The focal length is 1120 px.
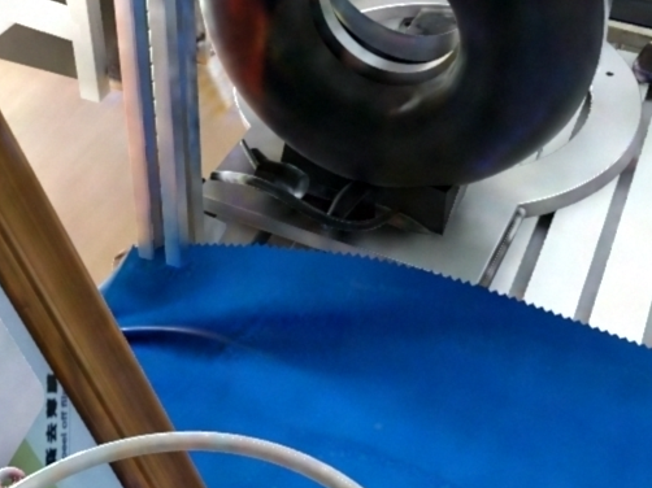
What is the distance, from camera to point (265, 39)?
664mm

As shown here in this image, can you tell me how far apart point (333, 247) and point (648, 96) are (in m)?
0.307

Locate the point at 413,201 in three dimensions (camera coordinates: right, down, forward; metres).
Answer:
(0.054, -0.026, 0.695)

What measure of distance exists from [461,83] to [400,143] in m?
0.057

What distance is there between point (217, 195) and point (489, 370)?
21.3 cm

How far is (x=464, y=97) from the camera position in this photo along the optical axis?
62.9 centimetres

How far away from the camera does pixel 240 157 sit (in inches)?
29.50

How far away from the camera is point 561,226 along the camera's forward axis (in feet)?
2.375

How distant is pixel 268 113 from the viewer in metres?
0.695

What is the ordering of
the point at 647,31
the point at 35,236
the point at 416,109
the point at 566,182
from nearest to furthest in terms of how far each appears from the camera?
the point at 35,236 → the point at 416,109 → the point at 566,182 → the point at 647,31

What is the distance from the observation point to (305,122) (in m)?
0.685

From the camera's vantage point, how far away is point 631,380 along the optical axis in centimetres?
61.5

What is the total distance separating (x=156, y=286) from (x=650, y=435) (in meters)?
0.286

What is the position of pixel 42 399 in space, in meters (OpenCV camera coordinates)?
(-0.088, 0.048, 0.345)

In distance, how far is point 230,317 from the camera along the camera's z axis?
2.103ft

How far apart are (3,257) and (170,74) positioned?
9.51 inches

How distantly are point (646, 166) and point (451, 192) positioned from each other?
0.559ft

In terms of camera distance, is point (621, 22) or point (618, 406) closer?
point (618, 406)

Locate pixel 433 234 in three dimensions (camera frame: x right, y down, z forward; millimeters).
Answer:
(66, -6, 698)

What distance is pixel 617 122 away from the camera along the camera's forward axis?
2.598 feet

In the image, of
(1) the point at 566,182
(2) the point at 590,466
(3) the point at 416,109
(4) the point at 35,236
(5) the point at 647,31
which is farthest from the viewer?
(5) the point at 647,31

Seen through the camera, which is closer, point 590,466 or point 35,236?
point 35,236

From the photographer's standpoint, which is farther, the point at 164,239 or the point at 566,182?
the point at 566,182
